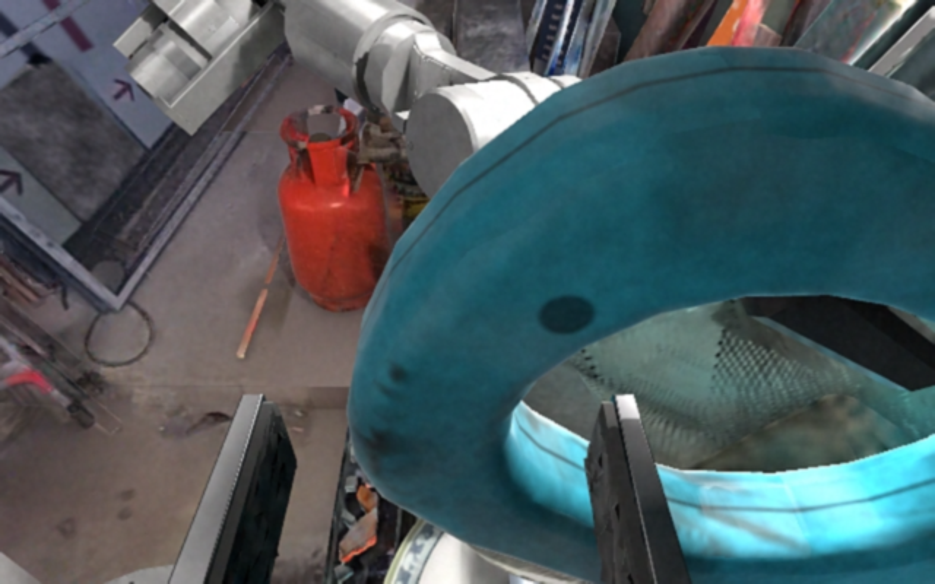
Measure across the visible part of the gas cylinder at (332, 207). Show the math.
Actual size ≈ 60.0 cm
Opposite edges: (312, 106), (354, 310)
Size in the image = √((354 − 312)² + (310 − 106)²) = 208 px
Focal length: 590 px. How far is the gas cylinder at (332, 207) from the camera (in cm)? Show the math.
Distance from the camera = focal length × actual size / size in the image = 590 × 60.0 / 208 = 170.2 cm
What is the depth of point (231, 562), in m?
0.090
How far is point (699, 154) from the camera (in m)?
0.073
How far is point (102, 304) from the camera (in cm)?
174.2
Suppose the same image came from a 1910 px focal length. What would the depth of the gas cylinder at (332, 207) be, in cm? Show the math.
Distance from the camera = focal length × actual size / size in the image = 1910 × 60.0 / 208 = 551.0 cm
